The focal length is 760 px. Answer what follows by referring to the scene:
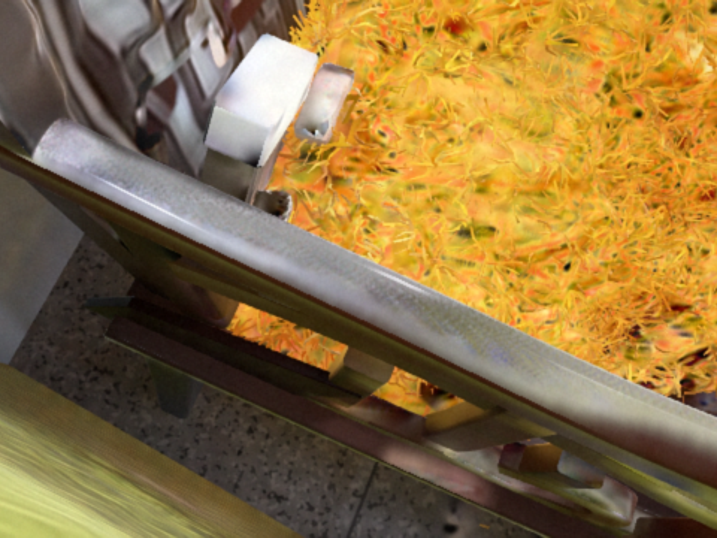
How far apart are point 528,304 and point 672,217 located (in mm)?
134

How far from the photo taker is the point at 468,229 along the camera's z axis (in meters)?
0.482

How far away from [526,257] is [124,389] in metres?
0.527

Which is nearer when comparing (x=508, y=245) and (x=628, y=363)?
(x=508, y=245)

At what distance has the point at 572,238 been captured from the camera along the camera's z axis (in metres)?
0.489

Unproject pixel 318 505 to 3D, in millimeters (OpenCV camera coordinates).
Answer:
(-44, 262, 839)

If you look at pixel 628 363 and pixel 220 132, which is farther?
pixel 628 363

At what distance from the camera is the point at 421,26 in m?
0.494

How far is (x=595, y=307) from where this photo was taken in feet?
1.704

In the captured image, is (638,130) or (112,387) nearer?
(638,130)

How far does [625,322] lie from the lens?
532mm

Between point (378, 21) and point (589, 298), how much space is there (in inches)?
8.85

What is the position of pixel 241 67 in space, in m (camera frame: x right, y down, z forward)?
(-0.062, -0.106, 0.398)

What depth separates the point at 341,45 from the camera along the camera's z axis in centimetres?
45.7

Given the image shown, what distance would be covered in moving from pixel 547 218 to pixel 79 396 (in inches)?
22.78

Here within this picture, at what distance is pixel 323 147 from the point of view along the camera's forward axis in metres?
0.441

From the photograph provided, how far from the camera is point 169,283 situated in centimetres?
42.5

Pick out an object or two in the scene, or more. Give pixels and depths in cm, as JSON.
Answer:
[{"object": "white block", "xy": [275, 76], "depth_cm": 40.1}]
